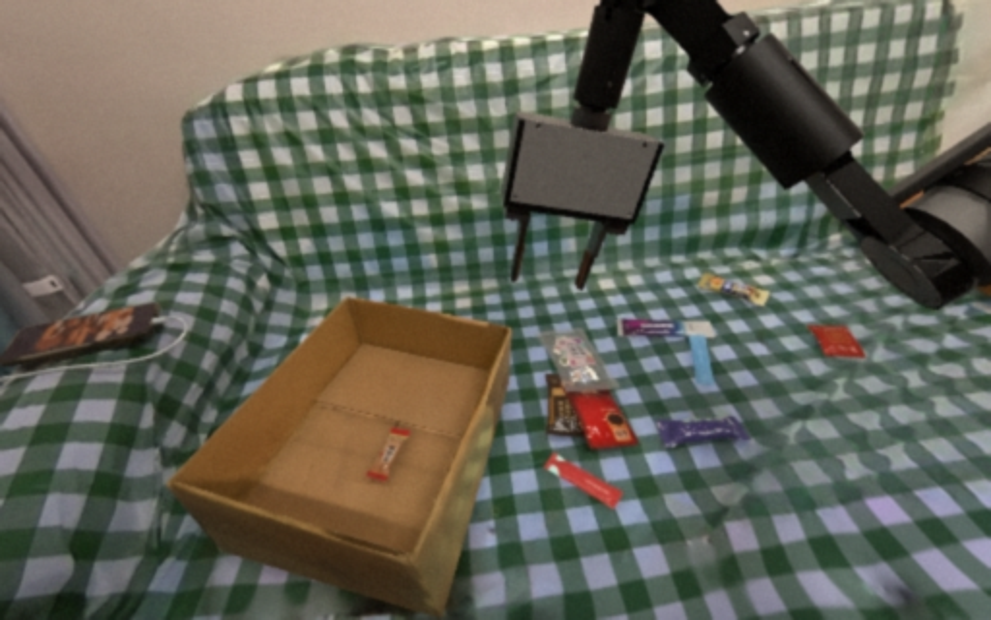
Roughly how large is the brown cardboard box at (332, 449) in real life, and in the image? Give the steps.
Actual size ≈ 35.5 cm
Opposite edges: (297, 575), (375, 302)
Size in pixels = √((375 − 297)² + (575 − 302)²) = 284 px
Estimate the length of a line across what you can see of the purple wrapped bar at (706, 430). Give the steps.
Actual size ≈ 10.7 cm
Opposite edges: (660, 434), (742, 428)
Size in pixels = √((742 − 660)² + (434 − 428)²) = 82 px
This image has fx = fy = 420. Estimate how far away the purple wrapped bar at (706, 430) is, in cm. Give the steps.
Depth = focal length × actual size ÷ size in pixels = 420 × 10.7 ÷ 82 = 54.8 cm
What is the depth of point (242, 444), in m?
0.482
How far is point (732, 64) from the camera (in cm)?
33.4
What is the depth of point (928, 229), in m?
0.317
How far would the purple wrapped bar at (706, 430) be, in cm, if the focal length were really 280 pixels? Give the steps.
Depth = focal length × actual size ÷ size in pixels = 280 × 10.7 ÷ 82 = 36.5 cm
